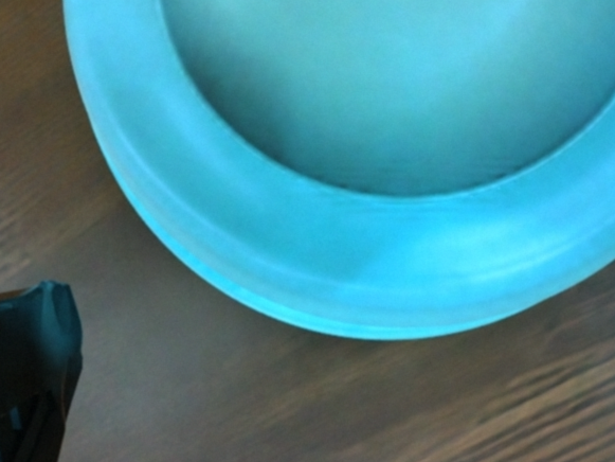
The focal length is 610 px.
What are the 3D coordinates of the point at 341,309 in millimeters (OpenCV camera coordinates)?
(8, 19, 150)

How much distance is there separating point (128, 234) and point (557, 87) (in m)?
0.14

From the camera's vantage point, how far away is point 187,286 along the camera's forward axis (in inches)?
8.12

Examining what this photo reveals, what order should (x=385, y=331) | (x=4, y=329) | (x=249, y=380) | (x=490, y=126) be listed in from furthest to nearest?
(x=249, y=380)
(x=385, y=331)
(x=490, y=126)
(x=4, y=329)

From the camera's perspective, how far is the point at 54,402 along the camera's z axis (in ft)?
0.26

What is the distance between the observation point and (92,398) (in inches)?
8.61

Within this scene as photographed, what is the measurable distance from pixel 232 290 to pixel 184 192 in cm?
3.8

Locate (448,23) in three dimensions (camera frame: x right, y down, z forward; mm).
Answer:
(33, -48, 140)

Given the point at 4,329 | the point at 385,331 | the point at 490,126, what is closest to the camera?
the point at 4,329

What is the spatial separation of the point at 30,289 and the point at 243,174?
0.228 ft

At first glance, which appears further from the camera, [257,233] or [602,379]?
[602,379]

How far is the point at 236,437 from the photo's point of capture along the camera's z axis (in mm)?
209

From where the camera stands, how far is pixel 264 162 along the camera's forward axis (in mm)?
142

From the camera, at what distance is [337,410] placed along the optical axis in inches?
7.87

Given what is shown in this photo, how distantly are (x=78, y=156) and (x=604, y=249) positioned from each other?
165 millimetres

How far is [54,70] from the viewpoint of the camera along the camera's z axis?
0.683ft

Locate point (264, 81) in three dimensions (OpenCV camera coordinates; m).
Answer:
(-0.010, -0.035, 0.144)

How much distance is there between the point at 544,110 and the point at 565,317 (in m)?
0.07

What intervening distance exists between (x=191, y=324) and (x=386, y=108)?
0.11 meters

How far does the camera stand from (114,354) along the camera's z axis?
0.705 ft

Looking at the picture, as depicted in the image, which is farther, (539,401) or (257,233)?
(539,401)

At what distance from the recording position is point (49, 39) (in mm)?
207

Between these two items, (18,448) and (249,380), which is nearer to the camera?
(18,448)
